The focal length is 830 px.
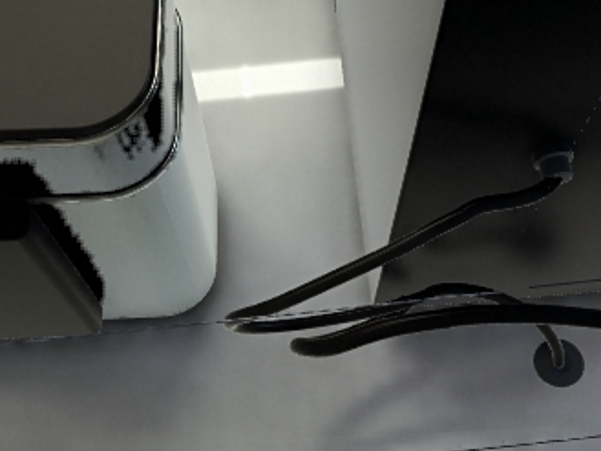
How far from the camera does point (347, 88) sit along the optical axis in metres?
0.552

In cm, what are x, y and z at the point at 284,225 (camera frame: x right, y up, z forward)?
(-1.1, 0.0, 53.6)

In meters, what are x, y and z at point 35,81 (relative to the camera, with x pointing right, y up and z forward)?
(-0.103, 0.056, 0.323)

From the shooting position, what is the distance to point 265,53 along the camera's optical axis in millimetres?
591

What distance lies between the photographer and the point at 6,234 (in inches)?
13.84

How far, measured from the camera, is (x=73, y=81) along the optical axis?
12.73 inches

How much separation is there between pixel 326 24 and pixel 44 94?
0.318m

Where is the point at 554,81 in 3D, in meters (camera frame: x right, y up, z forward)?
(0.089, 0.050, 0.296)

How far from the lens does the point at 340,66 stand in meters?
0.586

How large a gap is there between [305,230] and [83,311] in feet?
0.515

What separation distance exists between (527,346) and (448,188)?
17.7 cm

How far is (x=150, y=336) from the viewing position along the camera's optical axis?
0.505 meters

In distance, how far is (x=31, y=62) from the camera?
12.87 inches

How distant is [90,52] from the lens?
0.329m

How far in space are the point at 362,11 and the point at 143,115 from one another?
0.170 m

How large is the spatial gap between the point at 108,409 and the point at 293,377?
111 millimetres

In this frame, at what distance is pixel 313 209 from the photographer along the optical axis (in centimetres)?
54.0
